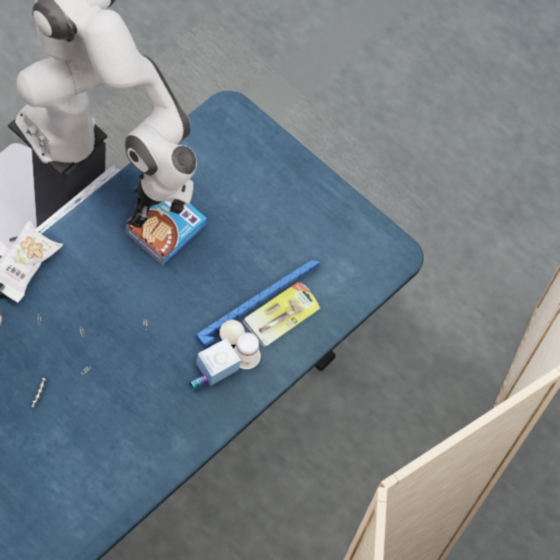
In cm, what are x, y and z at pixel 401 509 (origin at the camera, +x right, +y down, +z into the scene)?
(25.3, 47.9, 364.1)

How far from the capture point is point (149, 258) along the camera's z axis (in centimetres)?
453.9

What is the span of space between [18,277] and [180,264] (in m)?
0.420

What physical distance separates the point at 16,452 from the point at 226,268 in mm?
731

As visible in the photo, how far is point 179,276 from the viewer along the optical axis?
4.526m

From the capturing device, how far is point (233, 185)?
183.17 inches

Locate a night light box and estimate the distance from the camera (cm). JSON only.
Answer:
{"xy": [219, 363], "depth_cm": 436.2}

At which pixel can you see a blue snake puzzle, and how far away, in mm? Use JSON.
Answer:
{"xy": [201, 335], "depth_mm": 4436}

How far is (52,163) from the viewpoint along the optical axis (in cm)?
461.5

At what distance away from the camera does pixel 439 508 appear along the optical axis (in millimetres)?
3955

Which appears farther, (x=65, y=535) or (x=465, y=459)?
(x=65, y=535)

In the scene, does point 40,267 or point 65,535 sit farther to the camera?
point 40,267

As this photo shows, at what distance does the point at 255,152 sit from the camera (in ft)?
15.424

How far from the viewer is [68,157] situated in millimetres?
4605

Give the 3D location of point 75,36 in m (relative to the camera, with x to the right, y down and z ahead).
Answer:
(-0.491, -0.585, 4.191)

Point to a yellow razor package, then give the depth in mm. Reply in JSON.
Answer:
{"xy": [300, 307], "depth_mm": 4504}

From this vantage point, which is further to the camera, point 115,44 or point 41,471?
point 41,471

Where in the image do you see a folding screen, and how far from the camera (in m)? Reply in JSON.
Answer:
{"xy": [441, 514], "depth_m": 4.038}

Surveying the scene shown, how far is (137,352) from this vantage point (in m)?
4.427

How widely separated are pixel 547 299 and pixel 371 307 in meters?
0.758

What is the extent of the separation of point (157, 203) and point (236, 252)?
0.319m
